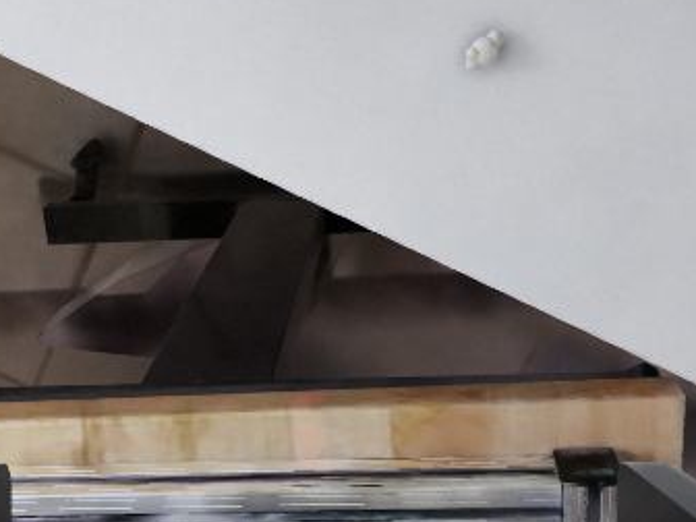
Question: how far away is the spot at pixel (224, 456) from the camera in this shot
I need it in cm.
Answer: 65.8 centimeters

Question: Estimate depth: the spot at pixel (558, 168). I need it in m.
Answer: 0.587 meters

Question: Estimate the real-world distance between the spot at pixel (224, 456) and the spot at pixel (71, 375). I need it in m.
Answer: 0.894 meters

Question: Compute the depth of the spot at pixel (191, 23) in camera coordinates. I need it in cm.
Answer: 57.2 centimeters

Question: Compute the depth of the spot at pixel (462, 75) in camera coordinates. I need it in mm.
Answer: 573 millimeters

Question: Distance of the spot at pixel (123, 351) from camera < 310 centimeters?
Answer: yes

